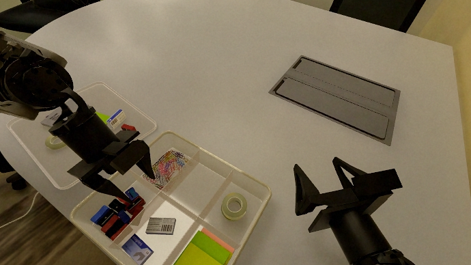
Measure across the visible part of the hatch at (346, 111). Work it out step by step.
Physical size ~ 36.1 cm
Endpoints: (282, 84), (386, 128)
Size in pixels = sqrt((386 - 282)**2 + (128 - 84)**2) = 113 px
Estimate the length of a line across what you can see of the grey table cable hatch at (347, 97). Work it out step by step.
Physical size ~ 40.2 cm
Endpoints: (286, 71), (395, 118)
Size in pixels = sqrt((395 - 286)**2 + (118 - 71)**2) = 119 px
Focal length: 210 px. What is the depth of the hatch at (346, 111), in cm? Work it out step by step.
Depth = focal length * physical size / size in pixels = 210 * 36.1 / 113 = 67.1 cm
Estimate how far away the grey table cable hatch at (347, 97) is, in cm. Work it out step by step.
Depth = focal length * physical size / size in pixels = 210 * 40.2 / 119 = 70.9 cm
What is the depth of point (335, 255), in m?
0.414
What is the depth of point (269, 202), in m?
0.474
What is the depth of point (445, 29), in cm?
131.8
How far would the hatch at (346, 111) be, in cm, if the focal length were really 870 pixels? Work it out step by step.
Depth = focal length * physical size / size in pixels = 870 * 36.1 / 113 = 277.9 cm
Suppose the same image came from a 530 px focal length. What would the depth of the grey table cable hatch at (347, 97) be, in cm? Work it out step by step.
Depth = focal length * physical size / size in pixels = 530 * 40.2 / 119 = 179.0 cm
